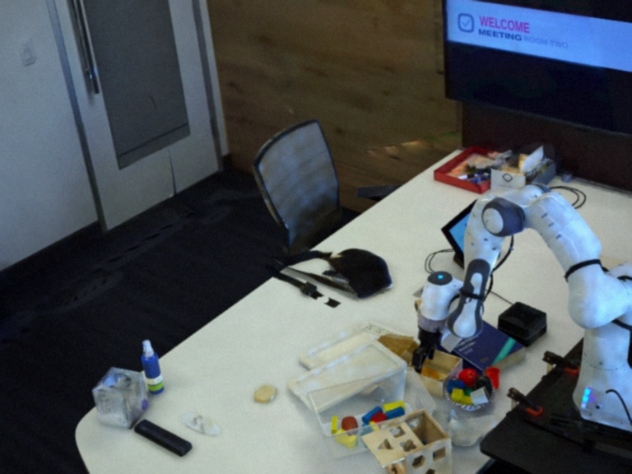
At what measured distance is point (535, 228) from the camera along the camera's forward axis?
7.779 feet

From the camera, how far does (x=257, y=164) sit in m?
3.743

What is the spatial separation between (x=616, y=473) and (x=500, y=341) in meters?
0.725

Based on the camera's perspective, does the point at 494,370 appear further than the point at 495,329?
No

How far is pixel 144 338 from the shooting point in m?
4.495

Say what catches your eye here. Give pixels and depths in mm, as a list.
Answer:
- tissue box (125, 399): 2760 mm
- black bag (368, 272): 3384 mm
- wooden shape sorter box (408, 455): 2435 mm
- black bar (174, 445): 2708 mm
- blue spray bottle (154, 373): 2906 mm
- chair (280, 163): 3914 mm

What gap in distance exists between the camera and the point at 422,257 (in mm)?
3521

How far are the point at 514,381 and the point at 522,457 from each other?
508 millimetres

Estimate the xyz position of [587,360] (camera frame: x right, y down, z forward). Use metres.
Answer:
(0.692, 0.313, 2.376)

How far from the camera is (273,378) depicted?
2.976m

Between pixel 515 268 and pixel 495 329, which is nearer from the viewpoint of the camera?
pixel 495 329

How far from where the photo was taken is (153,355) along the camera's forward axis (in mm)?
2891

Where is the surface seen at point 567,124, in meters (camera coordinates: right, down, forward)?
(1.009, -0.451, 3.751)

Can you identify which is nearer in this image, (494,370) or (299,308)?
(494,370)

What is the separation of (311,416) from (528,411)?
25.97 inches

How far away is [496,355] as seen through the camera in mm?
2910

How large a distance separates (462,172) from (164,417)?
6.061 feet

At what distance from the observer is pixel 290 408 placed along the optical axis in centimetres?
284.4
